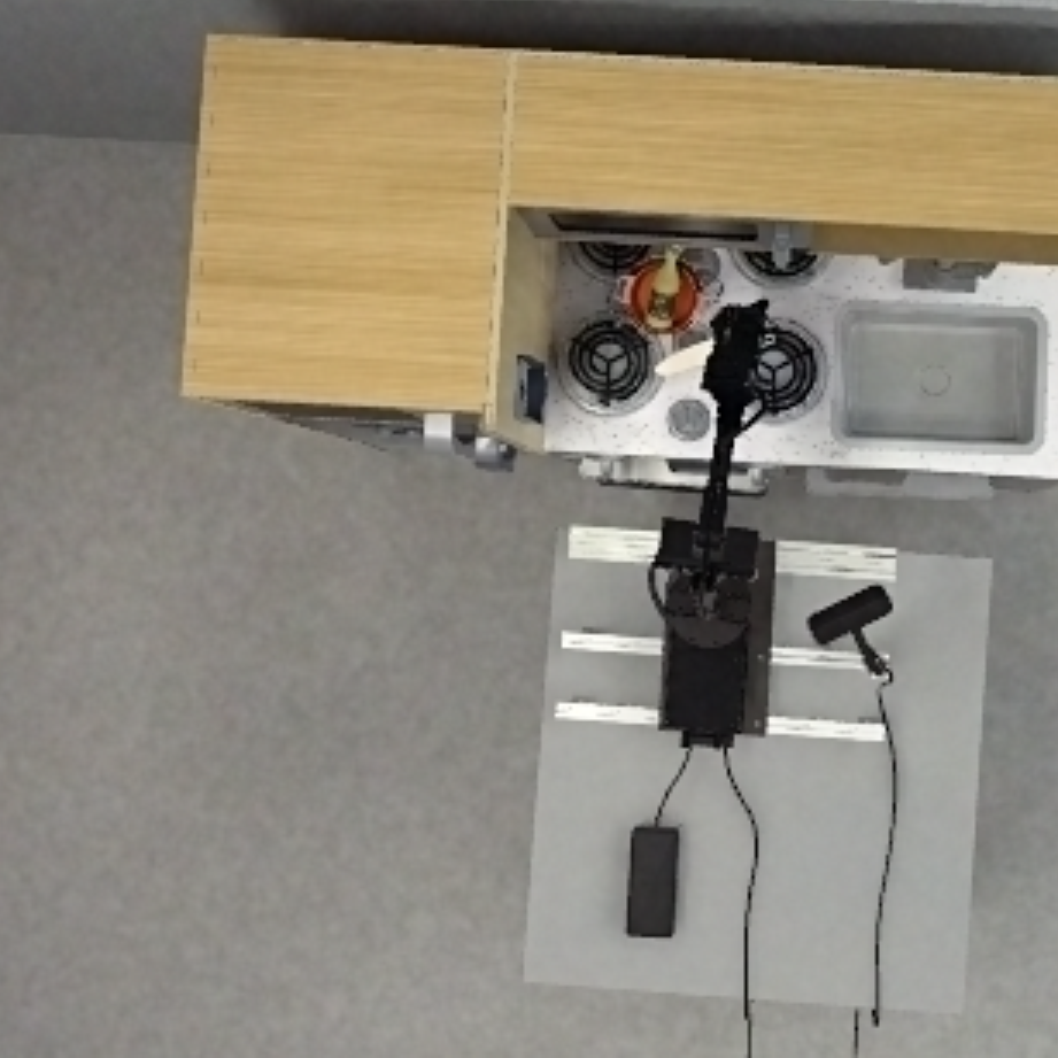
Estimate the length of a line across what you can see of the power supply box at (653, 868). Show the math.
True size ≈ 13.1 cm
Edges: (653, 827), (653, 937)
Size in pixels = 937 - 827 = 110 px
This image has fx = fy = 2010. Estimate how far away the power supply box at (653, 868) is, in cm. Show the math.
Distance from the camera = focal length · true size / size in pixels = 2010 · 13.1 / 110 = 239.4 cm
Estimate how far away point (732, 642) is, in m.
2.40
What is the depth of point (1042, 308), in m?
2.49
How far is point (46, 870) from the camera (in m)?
3.06
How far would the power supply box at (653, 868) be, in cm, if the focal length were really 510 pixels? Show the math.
Distance from the camera = focal length · true size / size in pixels = 510 · 13.1 / 110 = 60.7 cm
